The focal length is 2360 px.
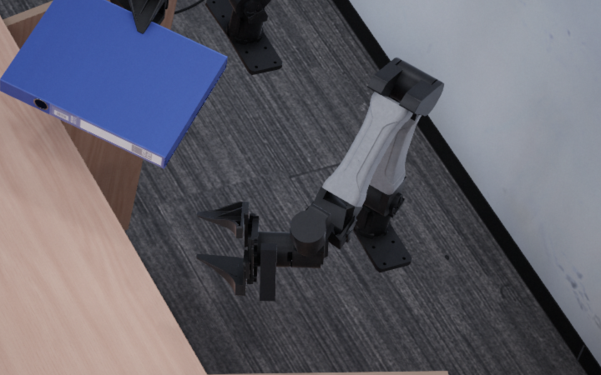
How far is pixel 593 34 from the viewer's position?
4.917 meters

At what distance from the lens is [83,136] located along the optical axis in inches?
189.00

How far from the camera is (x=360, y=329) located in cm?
518.6

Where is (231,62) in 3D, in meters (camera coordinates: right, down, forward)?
(-0.165, -0.302, 5.672)

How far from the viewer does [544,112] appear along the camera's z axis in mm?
5149

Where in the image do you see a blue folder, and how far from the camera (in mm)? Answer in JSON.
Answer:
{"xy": [143, 84], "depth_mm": 4024}

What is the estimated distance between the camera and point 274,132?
18.182ft

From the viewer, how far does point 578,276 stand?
5.178m

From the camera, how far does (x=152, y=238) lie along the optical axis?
5246mm

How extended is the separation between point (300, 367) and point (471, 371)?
384 mm

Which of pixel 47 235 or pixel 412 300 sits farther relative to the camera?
pixel 412 300

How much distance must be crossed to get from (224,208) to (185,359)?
0.861 ft

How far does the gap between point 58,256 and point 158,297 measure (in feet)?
0.604

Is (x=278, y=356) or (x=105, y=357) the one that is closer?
(x=105, y=357)

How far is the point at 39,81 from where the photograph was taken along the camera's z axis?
4.004 meters

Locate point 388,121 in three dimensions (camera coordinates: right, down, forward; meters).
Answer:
(0.142, -0.107, 3.809)

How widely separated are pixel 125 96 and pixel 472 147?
1.606 m
